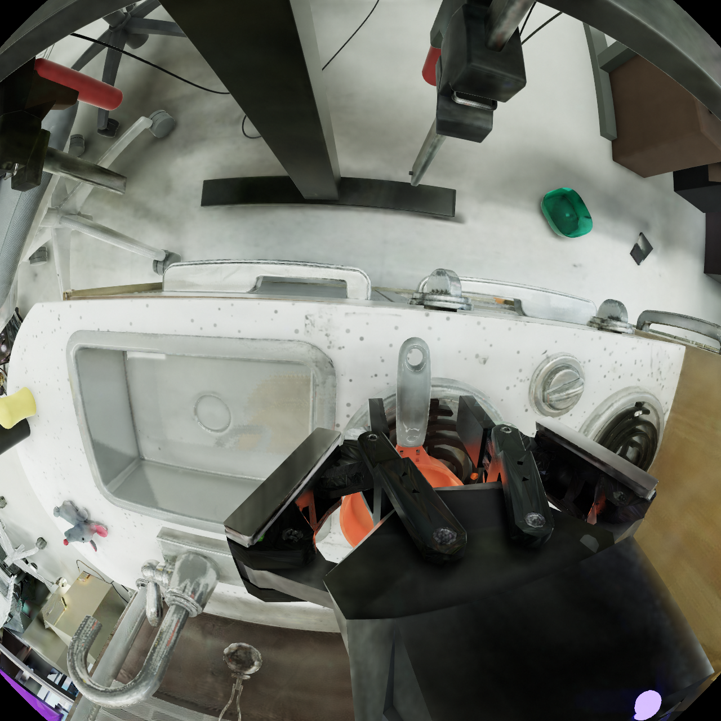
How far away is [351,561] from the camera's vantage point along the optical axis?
7.2 cm

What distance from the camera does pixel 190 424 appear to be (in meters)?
0.305

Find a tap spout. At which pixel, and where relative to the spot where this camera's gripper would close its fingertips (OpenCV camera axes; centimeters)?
[161, 662], offset (-18.0, 19.8, -3.4)

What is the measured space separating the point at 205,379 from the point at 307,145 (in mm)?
318

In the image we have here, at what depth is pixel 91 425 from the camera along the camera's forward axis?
0.238 meters

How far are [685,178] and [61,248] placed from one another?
74.89 inches

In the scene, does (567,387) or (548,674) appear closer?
(548,674)

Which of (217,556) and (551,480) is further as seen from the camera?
(217,556)

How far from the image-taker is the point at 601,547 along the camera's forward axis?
64 millimetres

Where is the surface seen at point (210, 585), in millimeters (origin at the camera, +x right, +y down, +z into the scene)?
(-136, 203, 227)

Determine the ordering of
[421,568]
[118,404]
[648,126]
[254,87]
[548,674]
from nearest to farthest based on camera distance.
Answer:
[548,674] → [421,568] → [254,87] → [118,404] → [648,126]

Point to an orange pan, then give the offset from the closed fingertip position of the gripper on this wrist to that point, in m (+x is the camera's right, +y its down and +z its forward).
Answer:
[415, 386], offset (-0.002, -0.013, 0.002)

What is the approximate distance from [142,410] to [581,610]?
1.258 feet

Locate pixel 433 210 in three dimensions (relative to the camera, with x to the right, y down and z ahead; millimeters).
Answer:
(166, -341, 684)

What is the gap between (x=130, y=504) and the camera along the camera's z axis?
25.1 centimetres

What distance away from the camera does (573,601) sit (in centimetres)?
3.4

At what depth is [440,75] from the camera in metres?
0.097

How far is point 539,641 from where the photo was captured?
2.9 centimetres

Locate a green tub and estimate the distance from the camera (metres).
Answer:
(555,208), 0.705 metres

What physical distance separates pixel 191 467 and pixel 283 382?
0.505 feet

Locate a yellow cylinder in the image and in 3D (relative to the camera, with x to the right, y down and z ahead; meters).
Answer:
[16,403], at (-0.352, 0.044, 0.201)

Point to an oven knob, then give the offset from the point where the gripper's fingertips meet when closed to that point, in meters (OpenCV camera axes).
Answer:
(450, 290), offset (0.038, -0.081, 0.071)

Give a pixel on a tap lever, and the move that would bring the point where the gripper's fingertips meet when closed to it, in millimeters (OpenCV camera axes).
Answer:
(155,569), offset (-224, 169, 51)
